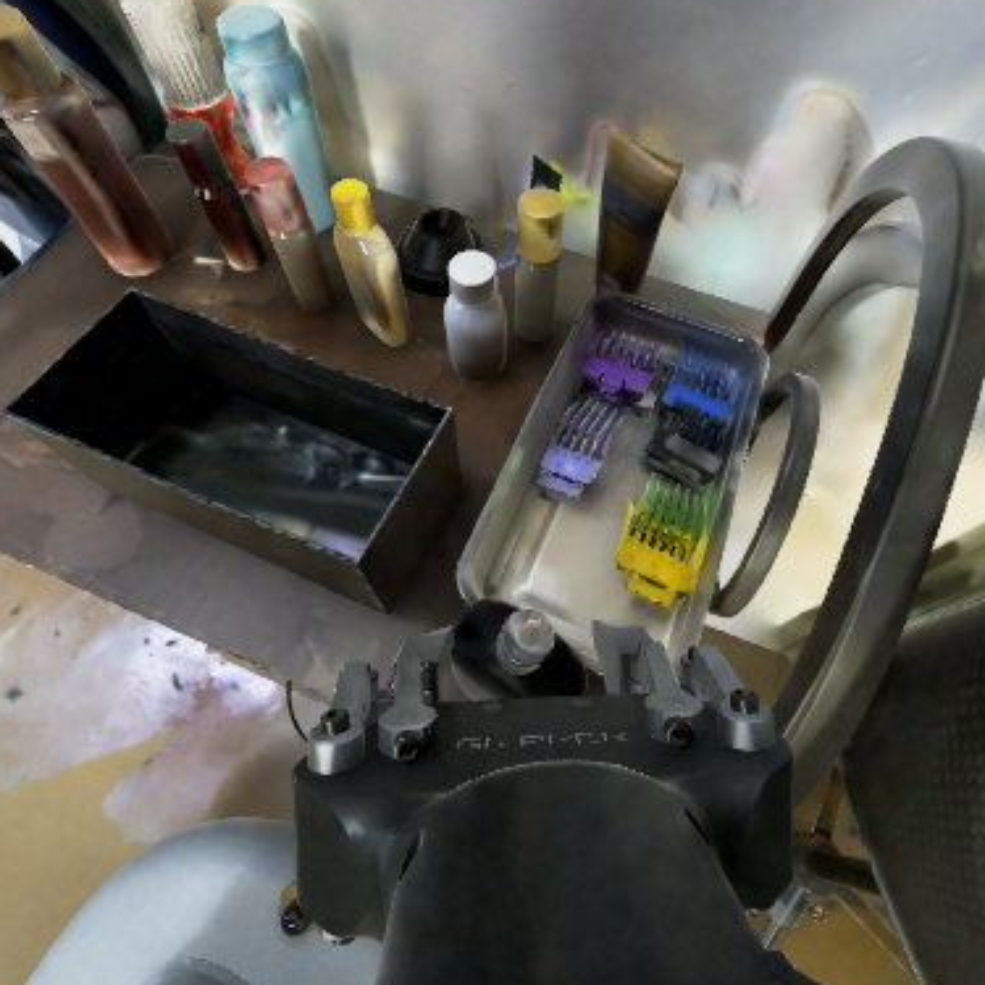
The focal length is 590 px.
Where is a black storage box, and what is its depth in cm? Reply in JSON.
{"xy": [253, 416], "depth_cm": 43.3}
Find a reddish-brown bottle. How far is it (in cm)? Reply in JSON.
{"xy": [51, 135], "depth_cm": 39.5}
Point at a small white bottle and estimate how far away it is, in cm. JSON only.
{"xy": [466, 334], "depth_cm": 40.9}
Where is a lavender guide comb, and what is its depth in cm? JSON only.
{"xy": [566, 458], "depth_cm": 39.5}
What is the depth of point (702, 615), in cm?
32.5
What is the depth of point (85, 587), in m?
0.374
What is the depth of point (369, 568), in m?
0.304
